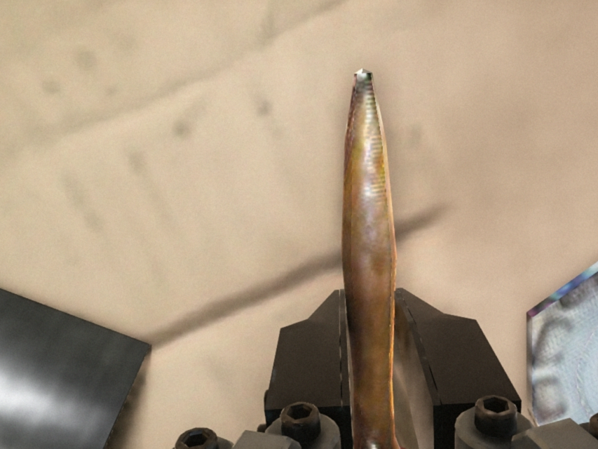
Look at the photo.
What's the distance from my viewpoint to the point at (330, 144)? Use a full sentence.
The depth of the point at (330, 144) is 14.4 cm.
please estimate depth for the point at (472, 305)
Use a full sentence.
From the viewpoint of this photo, the point at (472, 305) is 15.9 cm away.
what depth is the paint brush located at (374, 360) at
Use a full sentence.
The distance between the lens and the paint brush located at (374, 360) is 13.3 cm.
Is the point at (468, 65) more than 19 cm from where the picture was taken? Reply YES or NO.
NO
